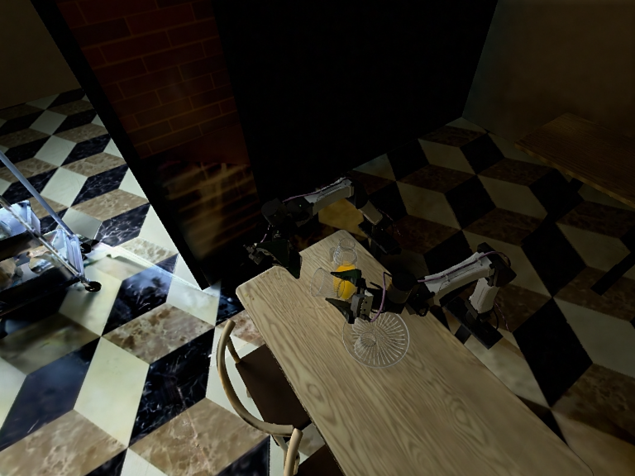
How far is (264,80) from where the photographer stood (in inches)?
79.82

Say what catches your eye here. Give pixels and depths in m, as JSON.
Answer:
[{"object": "clear glass", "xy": [322, 284], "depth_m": 0.917}]

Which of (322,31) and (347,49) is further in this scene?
(347,49)

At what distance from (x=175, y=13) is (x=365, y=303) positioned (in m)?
1.26

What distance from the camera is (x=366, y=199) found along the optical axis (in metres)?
1.21

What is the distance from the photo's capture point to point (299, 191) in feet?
9.31

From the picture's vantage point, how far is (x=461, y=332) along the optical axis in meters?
1.30

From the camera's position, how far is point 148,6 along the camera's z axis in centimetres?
115.9

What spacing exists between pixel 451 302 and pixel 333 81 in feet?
5.82

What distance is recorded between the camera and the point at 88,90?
1206 mm

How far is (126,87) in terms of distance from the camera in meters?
1.27

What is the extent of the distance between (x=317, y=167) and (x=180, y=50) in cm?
157.9

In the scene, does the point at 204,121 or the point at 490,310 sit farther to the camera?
the point at 204,121

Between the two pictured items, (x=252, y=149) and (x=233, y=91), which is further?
(x=252, y=149)

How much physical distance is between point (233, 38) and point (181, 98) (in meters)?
0.62

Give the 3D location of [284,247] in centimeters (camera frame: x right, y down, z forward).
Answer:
(-9.8, 2.8, 95.8)

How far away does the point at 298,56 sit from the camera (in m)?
2.06

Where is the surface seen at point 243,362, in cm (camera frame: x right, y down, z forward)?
(-32.6, 54.9, 143.8)
